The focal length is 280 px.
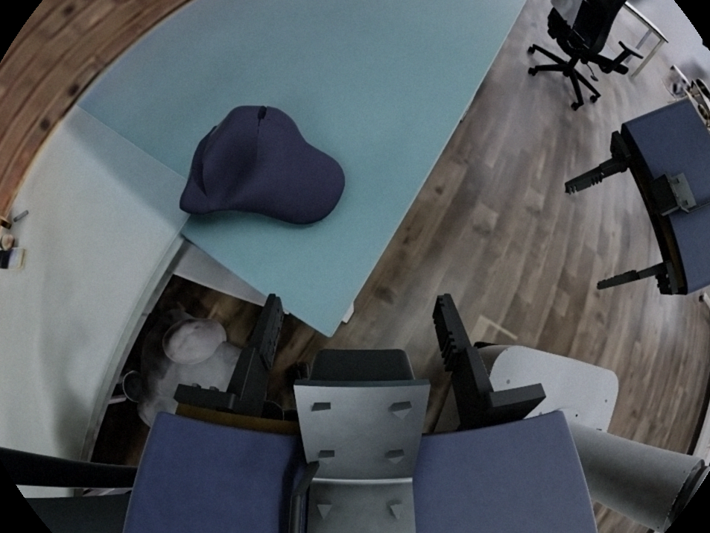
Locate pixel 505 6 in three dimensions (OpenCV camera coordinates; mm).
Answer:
(388, -671, 430)

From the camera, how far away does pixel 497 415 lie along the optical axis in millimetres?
87

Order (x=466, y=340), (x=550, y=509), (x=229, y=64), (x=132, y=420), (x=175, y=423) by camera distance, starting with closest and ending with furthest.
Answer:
1. (x=550, y=509)
2. (x=175, y=423)
3. (x=466, y=340)
4. (x=229, y=64)
5. (x=132, y=420)

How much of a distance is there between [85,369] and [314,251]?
1.140 ft

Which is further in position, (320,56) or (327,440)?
(320,56)

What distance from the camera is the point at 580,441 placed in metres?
0.447

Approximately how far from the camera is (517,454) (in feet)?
0.203

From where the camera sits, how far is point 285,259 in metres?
0.268

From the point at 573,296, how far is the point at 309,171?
1.322m

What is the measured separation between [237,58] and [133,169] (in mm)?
246

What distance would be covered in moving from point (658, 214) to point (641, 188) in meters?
0.038

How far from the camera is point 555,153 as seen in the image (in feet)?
3.963

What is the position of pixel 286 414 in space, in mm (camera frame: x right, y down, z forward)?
(-139, 298, 506)

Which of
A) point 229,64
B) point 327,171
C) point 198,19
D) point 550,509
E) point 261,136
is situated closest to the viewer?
point 550,509

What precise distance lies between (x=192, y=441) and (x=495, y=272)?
116.4cm

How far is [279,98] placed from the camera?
322 mm

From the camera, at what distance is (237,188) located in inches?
8.61

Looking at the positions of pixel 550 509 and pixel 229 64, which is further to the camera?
pixel 229 64

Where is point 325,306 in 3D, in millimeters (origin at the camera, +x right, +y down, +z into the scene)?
(-27, 36, 258)

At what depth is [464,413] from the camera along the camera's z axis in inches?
3.98

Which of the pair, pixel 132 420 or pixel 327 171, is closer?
pixel 327 171

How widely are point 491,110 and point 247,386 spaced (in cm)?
167.5

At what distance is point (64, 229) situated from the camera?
0.276 metres
